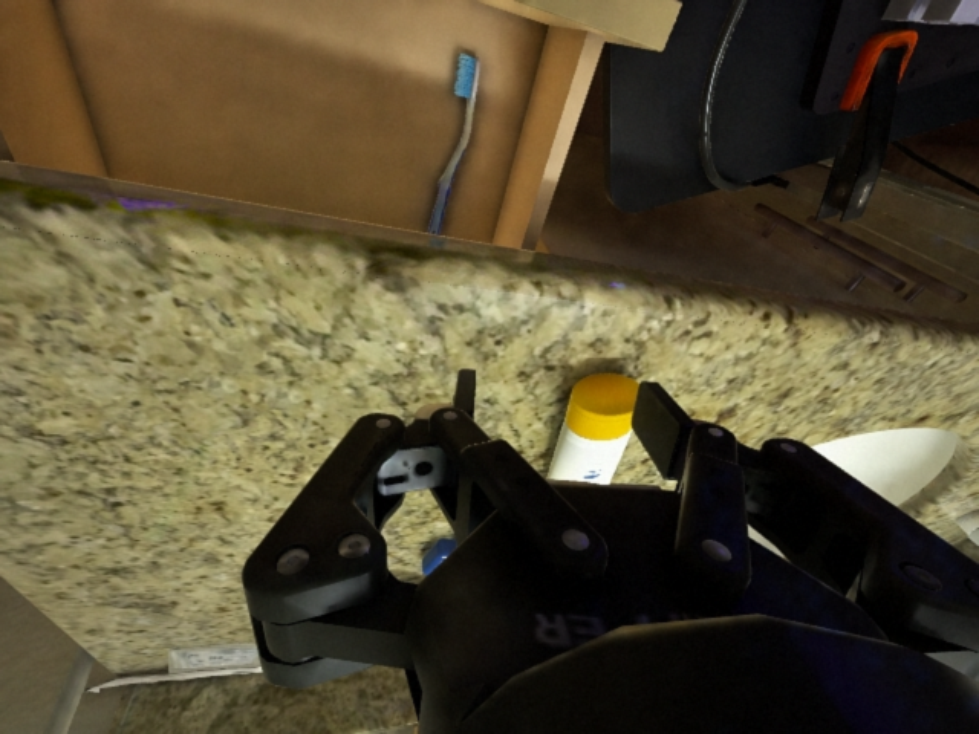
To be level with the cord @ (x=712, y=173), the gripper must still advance 149 millimetres.
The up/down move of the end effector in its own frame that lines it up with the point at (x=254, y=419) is 39 millimetres down.
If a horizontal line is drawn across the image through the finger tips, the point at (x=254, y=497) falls below it.
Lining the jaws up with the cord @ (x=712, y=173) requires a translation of 123 millimetres to the right and 90 millimetres up.
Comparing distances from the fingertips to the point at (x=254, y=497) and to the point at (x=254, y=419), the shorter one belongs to the point at (x=254, y=419).
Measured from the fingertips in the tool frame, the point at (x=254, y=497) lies 184 millimetres to the left, 110 millimetres down and 60 millimetres forward.
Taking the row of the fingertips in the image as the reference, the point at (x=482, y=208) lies above it.
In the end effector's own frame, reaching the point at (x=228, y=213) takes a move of 134 millimetres to the left, 69 millimetres up and 21 millimetres forward.
